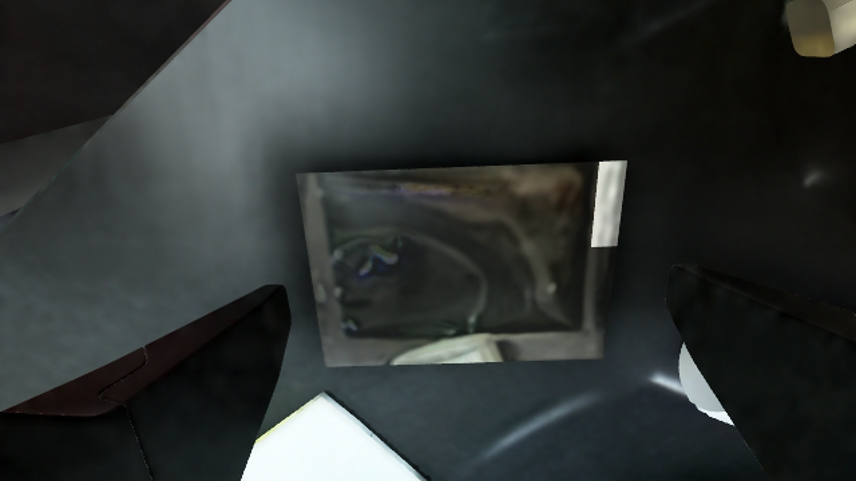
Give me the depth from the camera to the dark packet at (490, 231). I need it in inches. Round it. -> 5 inches
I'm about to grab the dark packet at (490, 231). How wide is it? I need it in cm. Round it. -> 8 centimetres
